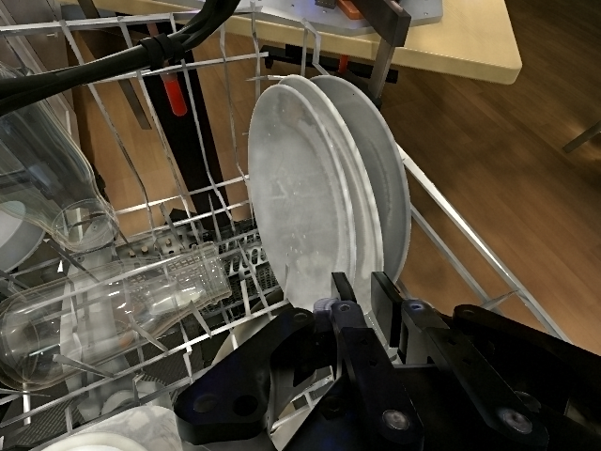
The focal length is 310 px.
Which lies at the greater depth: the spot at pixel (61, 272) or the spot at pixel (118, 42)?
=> the spot at pixel (118, 42)
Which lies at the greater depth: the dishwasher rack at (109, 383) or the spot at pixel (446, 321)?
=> the dishwasher rack at (109, 383)
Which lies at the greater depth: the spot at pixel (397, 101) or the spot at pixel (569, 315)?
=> the spot at pixel (397, 101)
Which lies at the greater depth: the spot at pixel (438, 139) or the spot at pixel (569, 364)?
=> the spot at pixel (438, 139)
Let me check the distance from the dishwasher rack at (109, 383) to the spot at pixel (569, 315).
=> 47.6 inches
